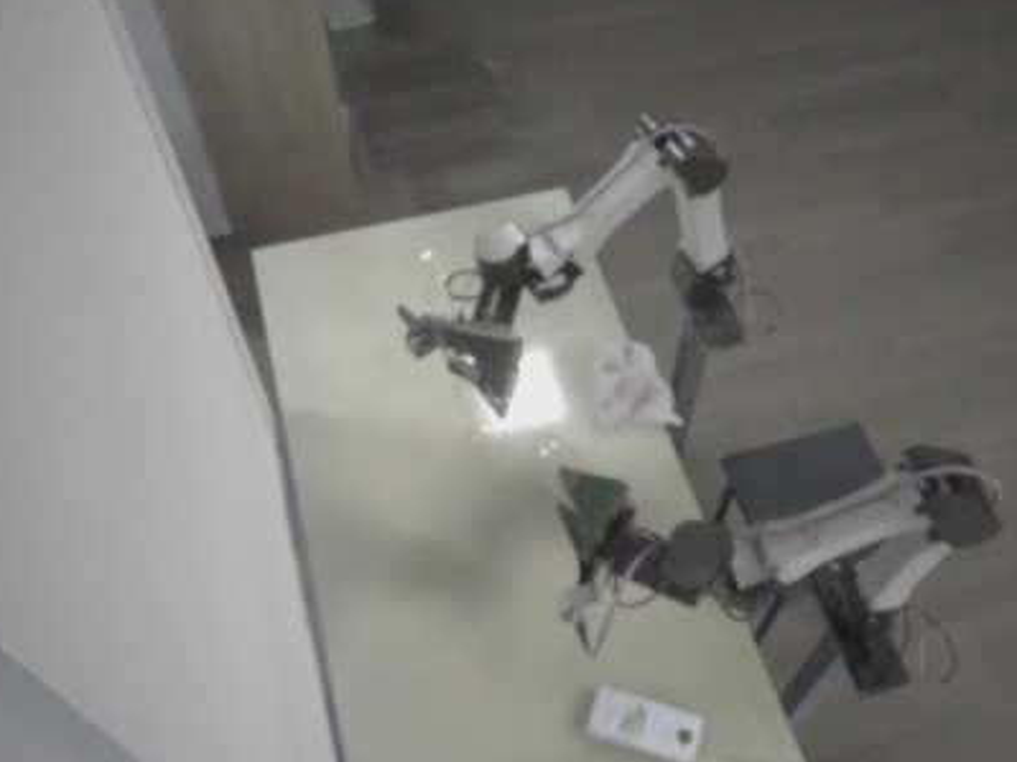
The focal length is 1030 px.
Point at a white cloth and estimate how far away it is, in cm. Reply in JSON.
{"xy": [620, 375], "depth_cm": 160.7}
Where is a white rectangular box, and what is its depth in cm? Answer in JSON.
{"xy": [651, 719], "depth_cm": 137.4}
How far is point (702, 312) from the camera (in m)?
1.750
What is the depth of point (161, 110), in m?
2.390
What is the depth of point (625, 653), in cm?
144.9
